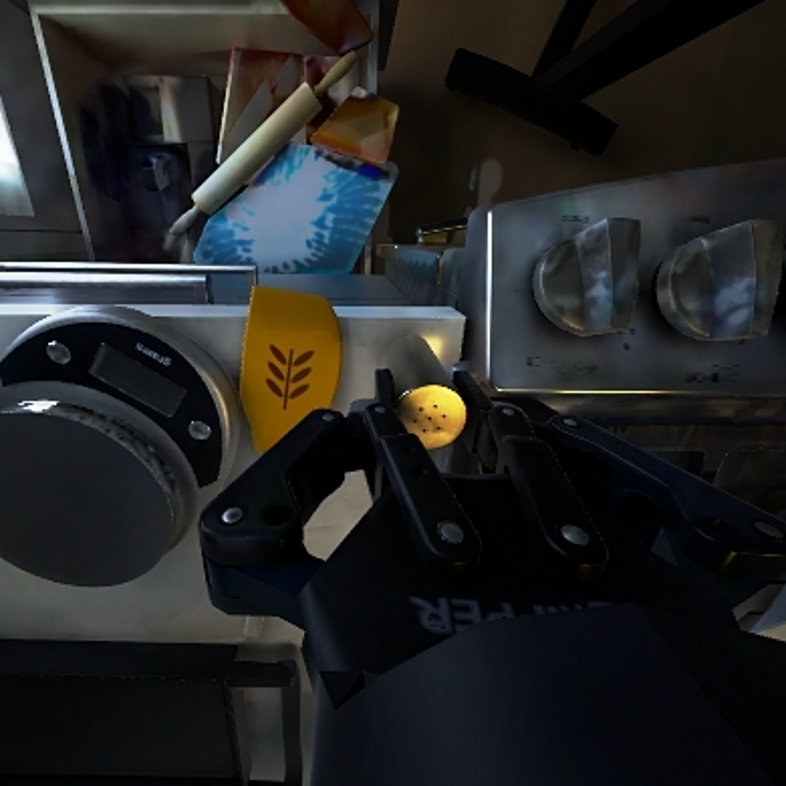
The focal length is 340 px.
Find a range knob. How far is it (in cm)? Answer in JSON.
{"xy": [601, 256], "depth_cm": 16.2}
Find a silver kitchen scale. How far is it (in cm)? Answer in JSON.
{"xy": [103, 424], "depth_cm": 20.4}
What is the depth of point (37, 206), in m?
0.72
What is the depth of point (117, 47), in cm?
70.2
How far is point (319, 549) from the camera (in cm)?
28.5
